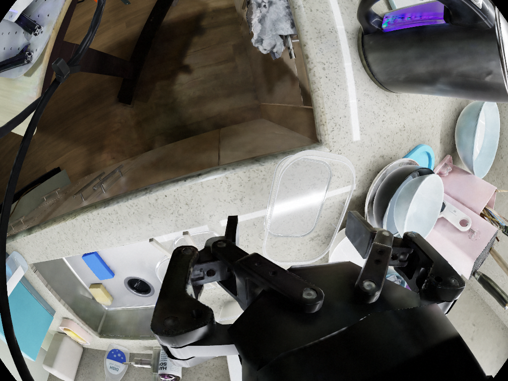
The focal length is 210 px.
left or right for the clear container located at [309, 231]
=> right
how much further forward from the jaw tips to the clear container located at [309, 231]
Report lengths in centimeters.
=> 19.5 cm
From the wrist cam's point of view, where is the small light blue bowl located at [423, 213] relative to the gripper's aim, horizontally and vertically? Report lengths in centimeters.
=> right: 34.6 cm / down: 8.5 cm
